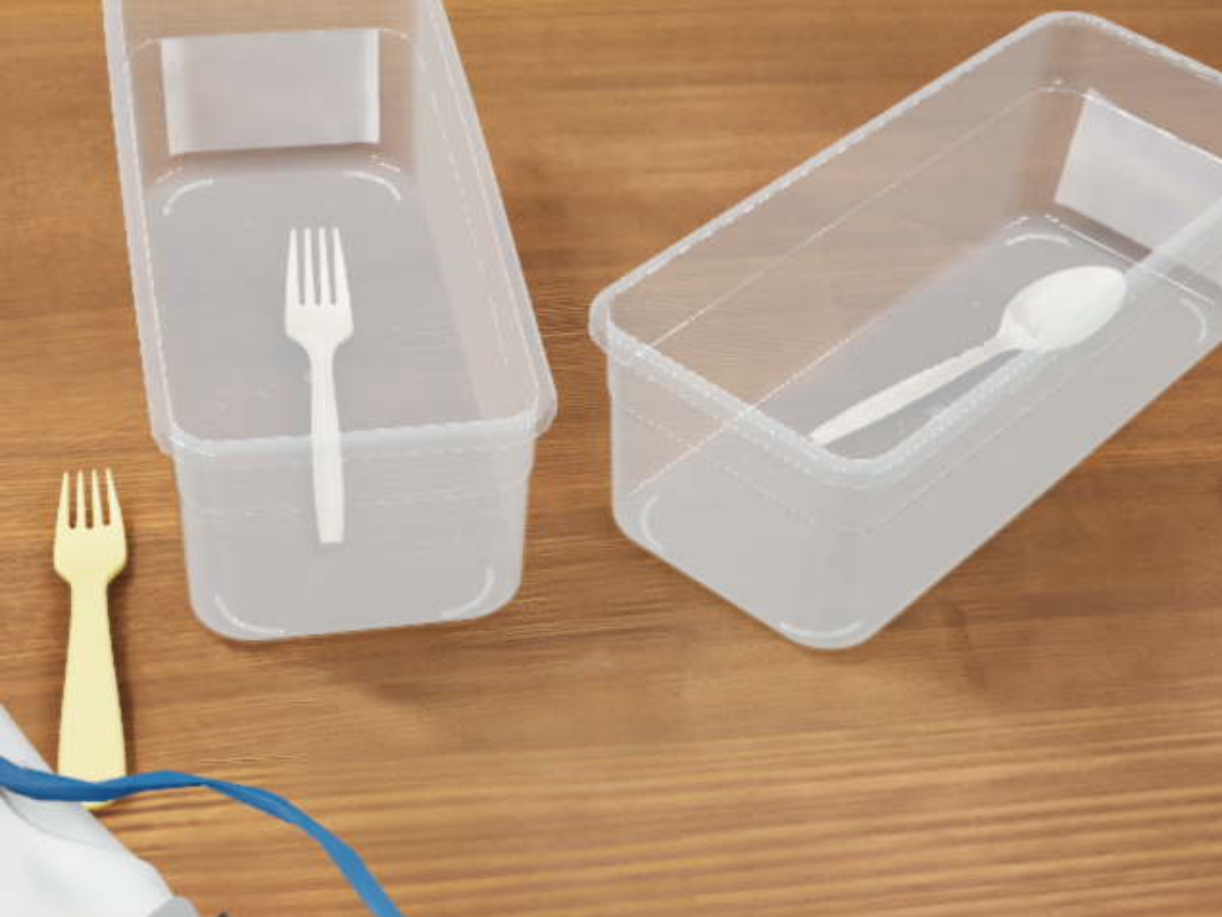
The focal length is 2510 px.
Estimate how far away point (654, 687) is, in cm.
88.0
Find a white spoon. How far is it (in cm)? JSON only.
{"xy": [1051, 304], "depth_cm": 105.5}
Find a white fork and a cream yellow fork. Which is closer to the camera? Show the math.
White fork: at (327, 323), depth ≈ 100.8 cm
Cream yellow fork: at (104, 744), depth ≈ 82.6 cm
Comparison: 82.6 < 100.8
Closer to the camera: cream yellow fork
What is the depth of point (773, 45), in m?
1.206
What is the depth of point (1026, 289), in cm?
105.1
